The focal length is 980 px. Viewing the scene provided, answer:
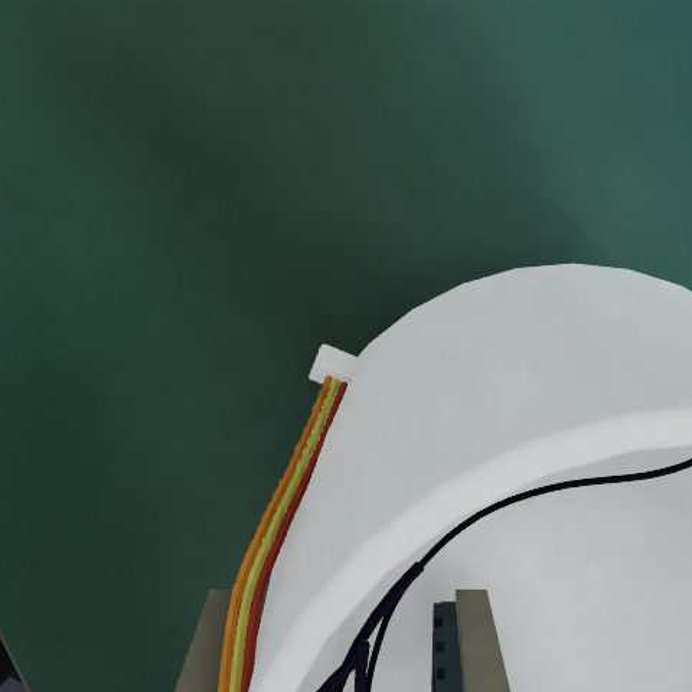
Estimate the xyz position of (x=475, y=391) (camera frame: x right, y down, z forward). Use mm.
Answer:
(15, 5, 113)

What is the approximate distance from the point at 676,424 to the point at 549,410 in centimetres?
1.3

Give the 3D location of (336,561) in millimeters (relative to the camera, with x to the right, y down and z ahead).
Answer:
(-1, 21, 99)

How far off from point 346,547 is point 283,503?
0.115 ft

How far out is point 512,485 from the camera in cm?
9.3

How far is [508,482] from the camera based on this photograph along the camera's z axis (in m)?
0.09

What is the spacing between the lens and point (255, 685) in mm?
101

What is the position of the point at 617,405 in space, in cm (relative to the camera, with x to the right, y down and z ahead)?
(2.6, 0.6, 9.4)

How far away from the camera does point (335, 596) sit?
0.315ft

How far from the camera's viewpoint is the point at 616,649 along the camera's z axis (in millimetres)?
156

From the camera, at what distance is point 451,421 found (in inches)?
4.25

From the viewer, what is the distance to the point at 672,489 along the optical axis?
0.471 feet

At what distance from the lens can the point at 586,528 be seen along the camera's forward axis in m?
0.15

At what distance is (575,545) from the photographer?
0.15 metres
